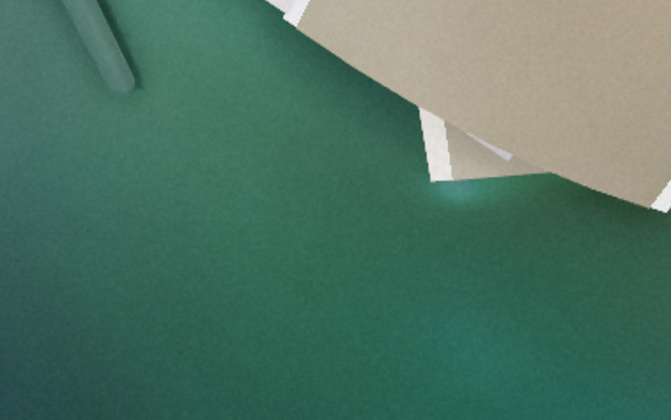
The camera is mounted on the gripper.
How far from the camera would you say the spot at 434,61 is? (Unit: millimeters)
261 mm
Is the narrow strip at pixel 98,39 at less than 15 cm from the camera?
no
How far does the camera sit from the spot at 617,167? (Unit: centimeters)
27.2 cm
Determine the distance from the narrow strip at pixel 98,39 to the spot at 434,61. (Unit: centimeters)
7.3 cm
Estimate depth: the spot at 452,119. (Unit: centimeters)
26.6 cm
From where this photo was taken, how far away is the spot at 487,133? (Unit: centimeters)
26.6 cm
